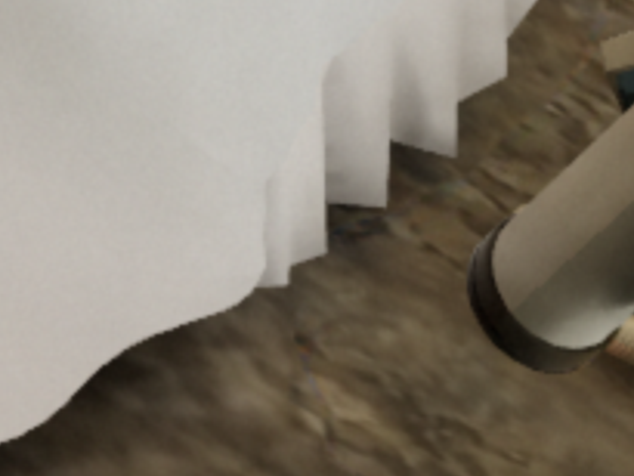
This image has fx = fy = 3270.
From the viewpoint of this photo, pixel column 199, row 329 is 44.6 cm away.
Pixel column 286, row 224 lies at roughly 44.3 cm from the camera.
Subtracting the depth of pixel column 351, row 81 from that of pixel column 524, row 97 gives 9.9 cm.
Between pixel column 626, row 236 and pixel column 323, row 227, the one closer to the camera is pixel column 626, row 236.
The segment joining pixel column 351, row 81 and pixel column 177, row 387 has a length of 5.8 cm.
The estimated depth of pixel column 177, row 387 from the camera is 43.1 cm.
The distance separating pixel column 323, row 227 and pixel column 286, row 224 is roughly 3.0 cm.
